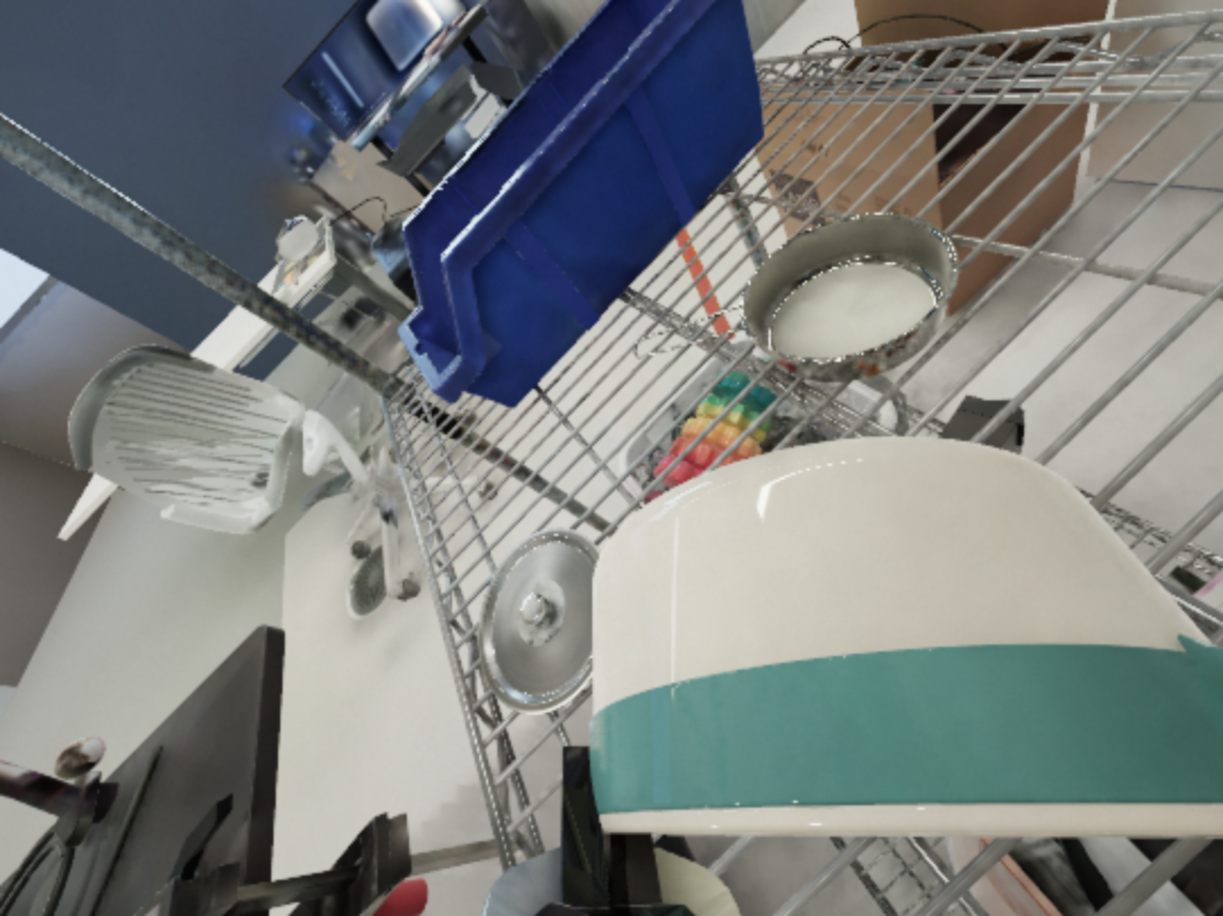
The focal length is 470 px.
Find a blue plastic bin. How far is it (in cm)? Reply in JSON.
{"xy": [532, 179], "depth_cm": 29.2}
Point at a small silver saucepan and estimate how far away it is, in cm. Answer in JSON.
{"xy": [853, 292], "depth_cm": 26.6}
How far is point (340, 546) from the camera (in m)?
1.784
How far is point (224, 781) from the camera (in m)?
0.302
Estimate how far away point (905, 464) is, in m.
0.084
